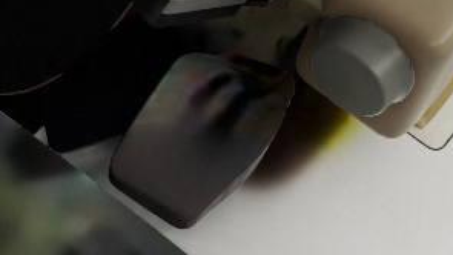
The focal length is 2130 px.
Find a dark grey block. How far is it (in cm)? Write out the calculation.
Position in the image: (215, 131)
Endpoints: (149, 95), (256, 166)
Span in pixels = sqrt((256 - 149)^2 + (166 - 95)^2) = 128 px
Actual span ≈ 11.6 cm
Distance from the camera = focal length * actual span / span in pixels = 2130 * 11.6 / 128 = 193.0 cm
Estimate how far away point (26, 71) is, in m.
2.52
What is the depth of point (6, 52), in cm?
252.9
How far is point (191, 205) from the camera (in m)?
1.89
